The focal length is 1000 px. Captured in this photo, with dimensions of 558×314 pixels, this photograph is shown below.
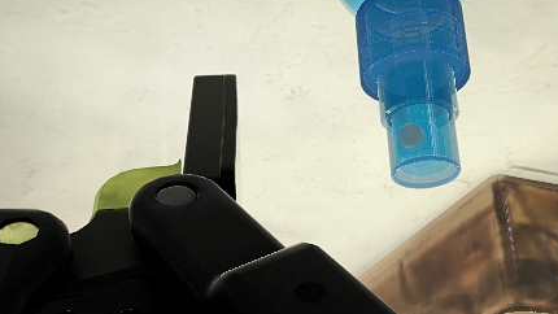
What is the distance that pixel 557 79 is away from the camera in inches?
16.02

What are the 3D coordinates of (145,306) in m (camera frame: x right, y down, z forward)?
(-0.016, 0.018, 0.120)

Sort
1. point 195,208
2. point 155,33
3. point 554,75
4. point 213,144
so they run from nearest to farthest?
point 195,208 < point 213,144 < point 155,33 < point 554,75

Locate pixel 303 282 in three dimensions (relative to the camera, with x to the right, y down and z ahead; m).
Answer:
(0.002, 0.012, 0.099)

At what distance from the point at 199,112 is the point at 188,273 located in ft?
0.14

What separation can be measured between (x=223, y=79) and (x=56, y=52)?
23.2 cm

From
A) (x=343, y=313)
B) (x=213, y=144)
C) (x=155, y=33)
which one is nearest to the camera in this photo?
(x=343, y=313)

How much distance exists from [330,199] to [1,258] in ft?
1.31

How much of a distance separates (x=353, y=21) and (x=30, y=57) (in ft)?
0.40

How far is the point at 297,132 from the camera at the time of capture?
441mm

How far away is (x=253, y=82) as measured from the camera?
40.0 centimetres

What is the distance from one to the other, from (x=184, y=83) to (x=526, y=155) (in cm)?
17.1

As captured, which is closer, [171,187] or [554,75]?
[171,187]

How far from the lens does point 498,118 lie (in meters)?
0.43

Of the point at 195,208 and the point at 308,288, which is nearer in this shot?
the point at 308,288

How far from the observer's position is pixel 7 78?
0.39 meters

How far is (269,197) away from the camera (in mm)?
502

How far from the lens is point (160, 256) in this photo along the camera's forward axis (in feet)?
0.38

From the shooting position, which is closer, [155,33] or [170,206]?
[170,206]

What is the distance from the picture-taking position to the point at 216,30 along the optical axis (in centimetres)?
36.6

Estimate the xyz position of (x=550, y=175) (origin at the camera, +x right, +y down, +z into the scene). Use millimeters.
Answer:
(134, 9, 490)

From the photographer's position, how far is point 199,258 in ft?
0.36

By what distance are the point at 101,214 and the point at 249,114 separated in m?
0.30
